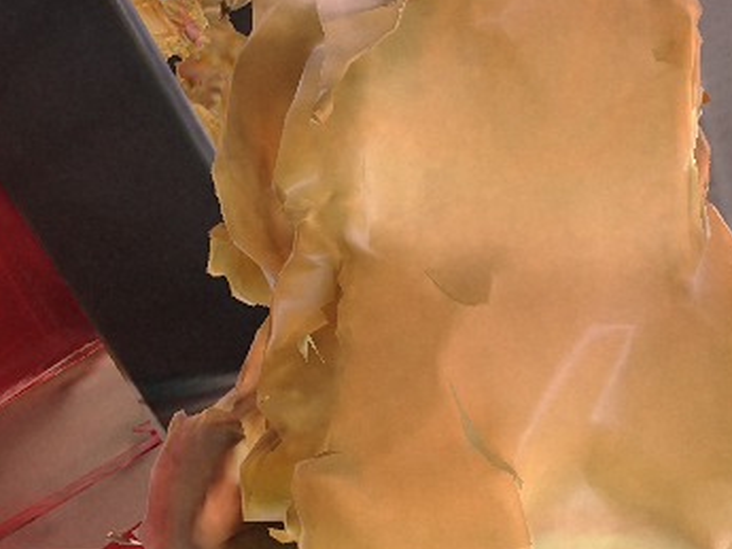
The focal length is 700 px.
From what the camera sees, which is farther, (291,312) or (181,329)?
(181,329)

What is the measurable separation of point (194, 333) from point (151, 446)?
48.6cm

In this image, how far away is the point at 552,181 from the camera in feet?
0.122

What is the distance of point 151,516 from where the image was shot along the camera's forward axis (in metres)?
0.048

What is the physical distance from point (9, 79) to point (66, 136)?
6.5 cm

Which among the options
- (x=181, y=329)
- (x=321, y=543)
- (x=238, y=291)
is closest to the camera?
(x=321, y=543)

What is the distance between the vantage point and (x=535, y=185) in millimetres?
37

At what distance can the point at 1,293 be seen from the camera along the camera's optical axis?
642mm

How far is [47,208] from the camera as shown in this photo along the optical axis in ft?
1.909

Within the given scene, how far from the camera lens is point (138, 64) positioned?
430 mm

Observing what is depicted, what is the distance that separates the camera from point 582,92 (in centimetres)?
3.7

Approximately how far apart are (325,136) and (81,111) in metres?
0.515

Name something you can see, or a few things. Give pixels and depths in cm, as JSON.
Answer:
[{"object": "red stool", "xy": [37, 325], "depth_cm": 63.6}]

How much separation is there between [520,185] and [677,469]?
0.017m

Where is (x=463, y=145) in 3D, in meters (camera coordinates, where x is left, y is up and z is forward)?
(-0.005, 0.007, 0.038)

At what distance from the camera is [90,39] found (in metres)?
0.455

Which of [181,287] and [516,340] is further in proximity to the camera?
[181,287]

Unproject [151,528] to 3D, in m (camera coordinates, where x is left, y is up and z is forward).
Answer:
(0.014, -0.017, 0.048)
